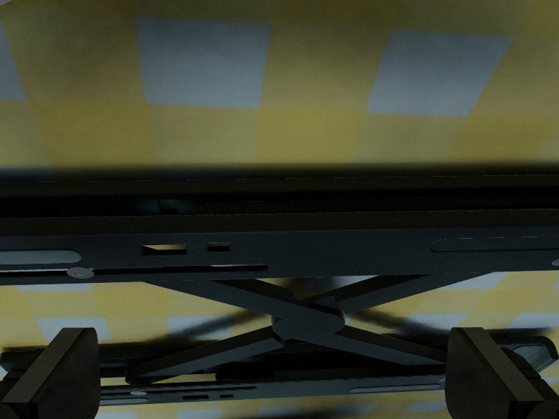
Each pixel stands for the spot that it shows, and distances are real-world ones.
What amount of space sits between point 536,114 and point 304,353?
16.9 cm

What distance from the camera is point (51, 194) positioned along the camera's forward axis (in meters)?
0.164

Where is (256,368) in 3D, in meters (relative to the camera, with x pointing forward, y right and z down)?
(0.294, -0.011, 0.078)

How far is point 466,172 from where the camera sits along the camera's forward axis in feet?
0.588

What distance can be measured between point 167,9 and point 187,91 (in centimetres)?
2.4

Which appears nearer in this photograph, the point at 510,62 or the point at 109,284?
the point at 510,62

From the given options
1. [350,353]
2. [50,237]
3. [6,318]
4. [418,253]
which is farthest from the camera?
[350,353]

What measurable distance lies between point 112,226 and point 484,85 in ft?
0.330

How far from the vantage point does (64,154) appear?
6.32 inches

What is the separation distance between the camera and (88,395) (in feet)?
0.450

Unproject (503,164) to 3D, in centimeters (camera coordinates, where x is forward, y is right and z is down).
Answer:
(17.7, 6.6, -1.3)

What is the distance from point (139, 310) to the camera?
25.1cm

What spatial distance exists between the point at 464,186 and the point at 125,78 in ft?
0.321

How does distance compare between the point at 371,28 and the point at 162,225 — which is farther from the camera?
the point at 162,225

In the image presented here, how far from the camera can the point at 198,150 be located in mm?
162

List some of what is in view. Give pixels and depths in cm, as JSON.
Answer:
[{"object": "black laptop stand", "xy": [428, 224], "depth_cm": 16.4}]

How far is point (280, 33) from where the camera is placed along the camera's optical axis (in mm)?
130

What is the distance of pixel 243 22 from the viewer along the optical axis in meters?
0.127
